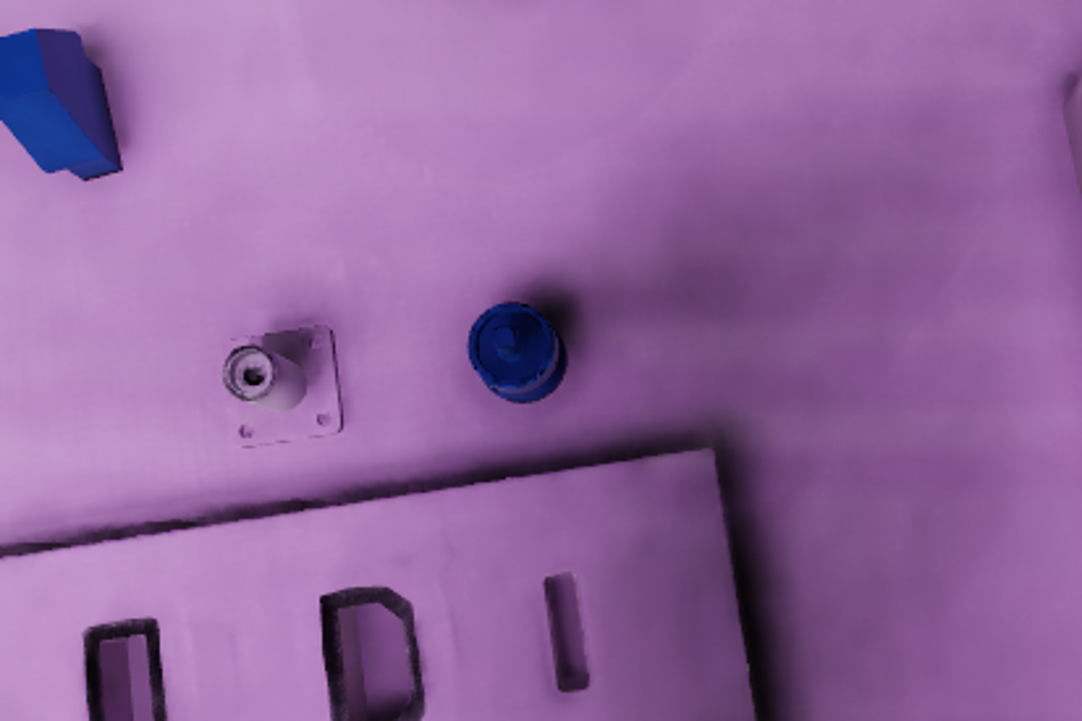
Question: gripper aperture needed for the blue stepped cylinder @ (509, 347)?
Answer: 0.013 meters.

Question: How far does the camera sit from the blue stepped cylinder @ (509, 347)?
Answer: 0.196 meters.

